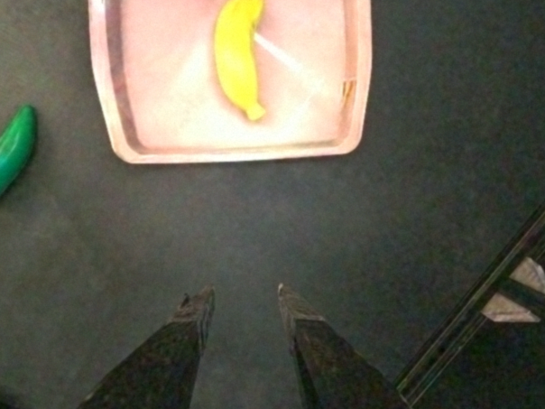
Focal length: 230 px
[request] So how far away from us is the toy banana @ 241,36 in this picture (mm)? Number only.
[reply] 149
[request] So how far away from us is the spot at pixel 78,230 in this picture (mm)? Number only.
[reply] 191
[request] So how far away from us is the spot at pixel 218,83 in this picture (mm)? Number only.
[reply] 182
